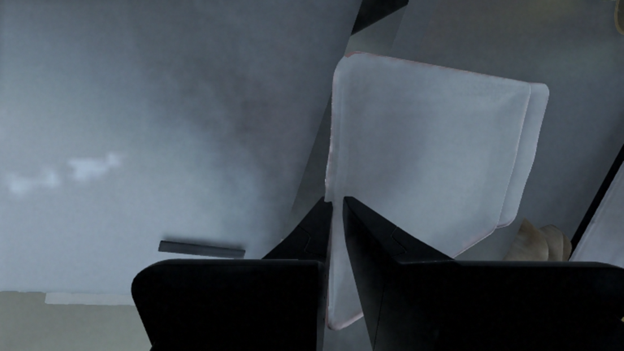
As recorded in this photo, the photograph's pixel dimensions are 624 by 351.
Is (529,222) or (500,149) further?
(529,222)

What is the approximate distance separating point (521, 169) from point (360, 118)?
0.212 meters

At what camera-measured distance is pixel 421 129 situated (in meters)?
0.140

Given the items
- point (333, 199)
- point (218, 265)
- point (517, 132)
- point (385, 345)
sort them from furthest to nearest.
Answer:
point (517, 132)
point (333, 199)
point (385, 345)
point (218, 265)

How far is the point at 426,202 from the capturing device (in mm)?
165

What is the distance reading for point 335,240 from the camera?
0.111 metres

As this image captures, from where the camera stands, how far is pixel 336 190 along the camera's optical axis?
0.339ft

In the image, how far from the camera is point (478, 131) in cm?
18.2

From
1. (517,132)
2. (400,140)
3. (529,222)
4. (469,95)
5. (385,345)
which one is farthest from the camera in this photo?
(529,222)

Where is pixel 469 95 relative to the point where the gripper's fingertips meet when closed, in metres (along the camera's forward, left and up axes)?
(0.044, -0.092, 0.067)

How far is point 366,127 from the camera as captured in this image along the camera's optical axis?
0.378 feet

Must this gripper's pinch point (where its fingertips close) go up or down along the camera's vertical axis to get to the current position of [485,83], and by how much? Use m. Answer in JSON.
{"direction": "up", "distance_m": 0.074}

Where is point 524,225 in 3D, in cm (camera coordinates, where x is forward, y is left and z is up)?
(26.7, -24.0, -5.7)

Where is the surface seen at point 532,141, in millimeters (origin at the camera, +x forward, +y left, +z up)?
(217, -202, 31)

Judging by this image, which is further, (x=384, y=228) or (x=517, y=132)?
(x=517, y=132)

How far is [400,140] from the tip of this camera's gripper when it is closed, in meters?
0.057

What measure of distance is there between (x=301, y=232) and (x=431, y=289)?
37mm

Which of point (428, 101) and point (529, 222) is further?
point (529, 222)

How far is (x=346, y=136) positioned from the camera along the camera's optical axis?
0.346ft

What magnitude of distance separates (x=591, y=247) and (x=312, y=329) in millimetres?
413

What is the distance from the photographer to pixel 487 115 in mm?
184

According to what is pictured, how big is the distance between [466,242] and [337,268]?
0.464 ft

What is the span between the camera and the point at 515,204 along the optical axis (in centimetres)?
23.4

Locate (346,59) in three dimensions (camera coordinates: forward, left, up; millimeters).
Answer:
(86, -13, 42)

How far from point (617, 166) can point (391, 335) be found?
0.421m

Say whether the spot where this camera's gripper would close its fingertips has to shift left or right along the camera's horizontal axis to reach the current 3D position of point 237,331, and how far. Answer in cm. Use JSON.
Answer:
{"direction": "left", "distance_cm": 2.3}
